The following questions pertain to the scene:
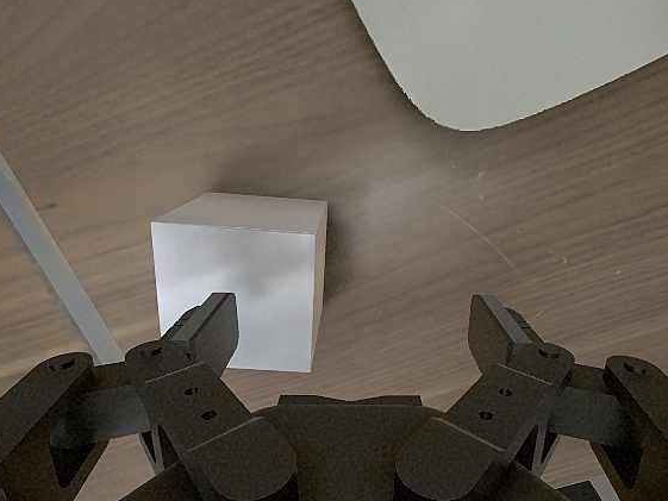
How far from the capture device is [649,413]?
78mm

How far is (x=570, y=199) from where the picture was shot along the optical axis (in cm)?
21.8

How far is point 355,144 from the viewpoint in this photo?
0.216 meters

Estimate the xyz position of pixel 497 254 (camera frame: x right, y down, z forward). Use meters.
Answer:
(0.096, 0.002, 0.231)

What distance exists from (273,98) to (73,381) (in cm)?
16.1

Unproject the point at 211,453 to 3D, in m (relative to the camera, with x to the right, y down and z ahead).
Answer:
(-0.018, 0.031, 0.063)

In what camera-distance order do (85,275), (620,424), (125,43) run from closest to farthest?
(620,424) → (125,43) → (85,275)

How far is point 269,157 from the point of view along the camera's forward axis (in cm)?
22.1

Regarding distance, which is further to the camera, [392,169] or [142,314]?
[142,314]

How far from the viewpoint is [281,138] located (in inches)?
8.57

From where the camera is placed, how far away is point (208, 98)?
214 millimetres

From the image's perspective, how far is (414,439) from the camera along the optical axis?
0.208 feet

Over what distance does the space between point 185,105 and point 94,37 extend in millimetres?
50

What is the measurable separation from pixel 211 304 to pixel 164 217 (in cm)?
5.7

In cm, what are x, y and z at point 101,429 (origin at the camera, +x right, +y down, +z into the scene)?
(-5.5, 4.3, 10.2)

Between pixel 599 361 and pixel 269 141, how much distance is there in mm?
243

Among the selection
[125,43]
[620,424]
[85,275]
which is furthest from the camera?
[85,275]

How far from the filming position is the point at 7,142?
8.93 inches

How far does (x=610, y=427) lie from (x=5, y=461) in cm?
12.4

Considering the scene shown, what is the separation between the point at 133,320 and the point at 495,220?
223 mm

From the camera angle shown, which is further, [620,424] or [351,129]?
[351,129]

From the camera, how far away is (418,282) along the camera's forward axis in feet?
0.784

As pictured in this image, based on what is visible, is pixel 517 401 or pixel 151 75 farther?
pixel 151 75
